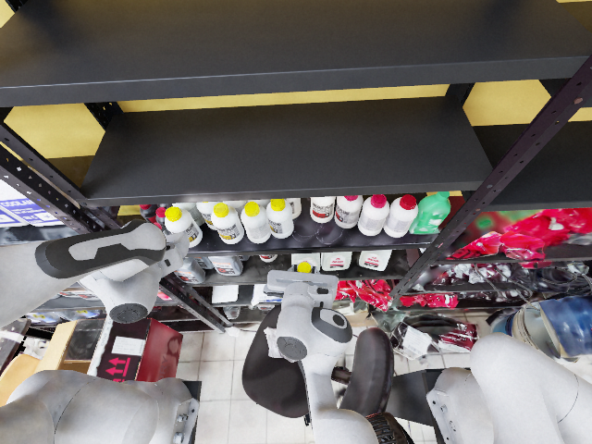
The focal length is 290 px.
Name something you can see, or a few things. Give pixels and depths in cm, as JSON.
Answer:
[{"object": "red packet", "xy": [483, 249], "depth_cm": 106.5}, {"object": "crumpled plastic bag", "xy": [462, 274], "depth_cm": 141.3}, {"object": "white bottle", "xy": [365, 226], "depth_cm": 89.4}]

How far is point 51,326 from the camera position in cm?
156.1

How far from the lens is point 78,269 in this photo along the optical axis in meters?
0.423

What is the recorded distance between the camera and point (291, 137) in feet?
2.416

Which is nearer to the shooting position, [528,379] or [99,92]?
[99,92]

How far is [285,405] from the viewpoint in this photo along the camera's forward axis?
124.7 centimetres

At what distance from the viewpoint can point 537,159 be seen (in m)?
0.823

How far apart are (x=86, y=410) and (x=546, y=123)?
2.949 feet

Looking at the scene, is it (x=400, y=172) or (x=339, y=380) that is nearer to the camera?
(x=400, y=172)

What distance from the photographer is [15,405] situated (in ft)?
1.279

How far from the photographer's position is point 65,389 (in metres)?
0.479

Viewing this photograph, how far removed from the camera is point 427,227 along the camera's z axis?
2.915 feet

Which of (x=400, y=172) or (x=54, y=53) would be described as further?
(x=400, y=172)

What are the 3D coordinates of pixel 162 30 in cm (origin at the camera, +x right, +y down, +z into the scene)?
(-22.3, -32.0, 48.4)

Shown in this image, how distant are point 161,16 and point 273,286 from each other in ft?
2.059

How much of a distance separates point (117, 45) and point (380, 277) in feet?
3.548

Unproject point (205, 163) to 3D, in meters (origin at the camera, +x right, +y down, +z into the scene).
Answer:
(-0.219, -0.142, 0.702)

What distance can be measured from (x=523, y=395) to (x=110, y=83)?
774 mm
